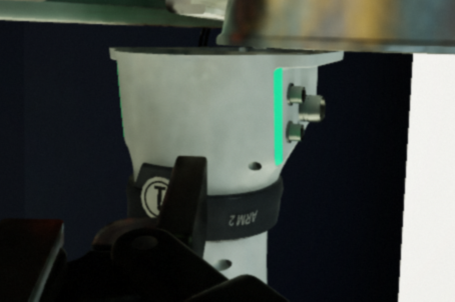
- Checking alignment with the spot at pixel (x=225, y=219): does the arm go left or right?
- left
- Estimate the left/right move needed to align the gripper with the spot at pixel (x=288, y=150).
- 0.9 cm to the left, more or less.
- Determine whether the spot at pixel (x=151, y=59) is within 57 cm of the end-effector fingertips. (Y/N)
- Y
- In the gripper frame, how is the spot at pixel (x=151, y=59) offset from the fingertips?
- The gripper should go 10.9 cm to the left, 5.3 cm down and 28.7 cm forward.
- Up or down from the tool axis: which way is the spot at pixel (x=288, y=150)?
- For pointing at the spot at pixel (x=288, y=150), the required vertical shift in the tool frame is down.
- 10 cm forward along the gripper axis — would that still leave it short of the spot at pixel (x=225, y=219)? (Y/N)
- Y
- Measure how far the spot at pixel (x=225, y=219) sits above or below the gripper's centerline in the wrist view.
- The spot at pixel (x=225, y=219) is 16.8 cm down.
